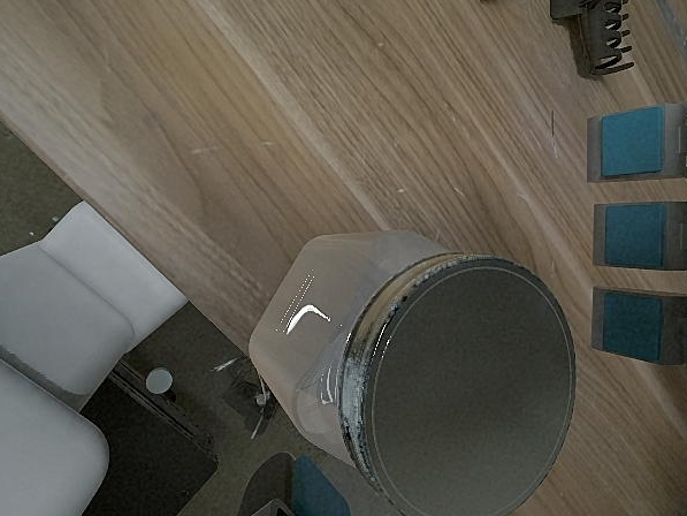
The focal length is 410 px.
Q: I need to know which of the point at <214, 50> and the point at <383, 195> is farther from the camera.
[A] the point at <383, 195>
[B] the point at <214, 50>
A: A
Q: What's the distance to the point at <154, 107> from the camera position?
[A] 34 centimeters
[B] 21 centimeters
A: B
Q: Find the depth of the point at <277, 441>.
[A] 47 centimeters
[B] 73 centimeters
[C] 113 centimeters
A: C
